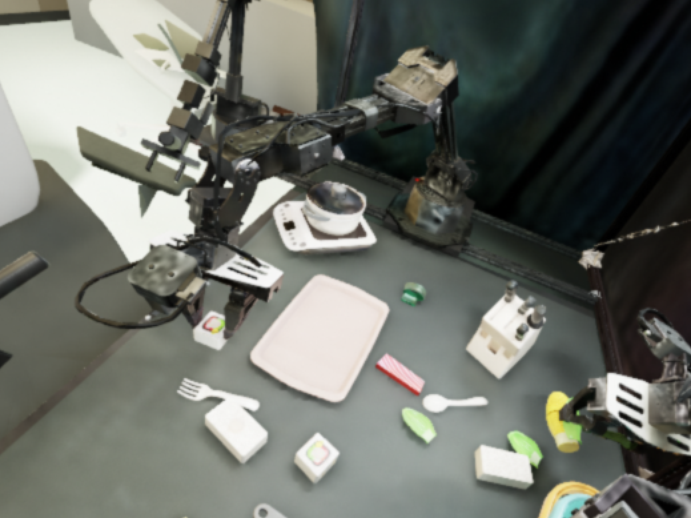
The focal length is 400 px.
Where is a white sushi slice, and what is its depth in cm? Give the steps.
Position in the image: (212, 325)
Edge pixels: (206, 344), (218, 314)
Apparent size = sqrt((218 - 206)**2 + (344 - 314)**2) = 32 px
True size ~ 4.1 cm
Distance = focal length * true size / apparent size = 400 * 4.1 / 32 = 51.2 cm
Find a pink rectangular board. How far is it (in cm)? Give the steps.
Position in the image: (320, 345)
Edge pixels: (282, 314), (366, 360)
Apparent size = sqrt((366 - 282)**2 + (360 - 314)**2) = 96 px
True size ~ 15.3 cm
Distance = focal length * true size / apparent size = 400 * 15.3 / 96 = 63.8 cm
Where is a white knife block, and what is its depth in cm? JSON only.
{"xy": [495, 348], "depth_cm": 67.6}
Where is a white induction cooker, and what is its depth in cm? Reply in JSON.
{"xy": [290, 233], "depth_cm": 77.5}
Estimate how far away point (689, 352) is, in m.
0.455
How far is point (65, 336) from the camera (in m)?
0.756
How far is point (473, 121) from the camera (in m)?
0.997
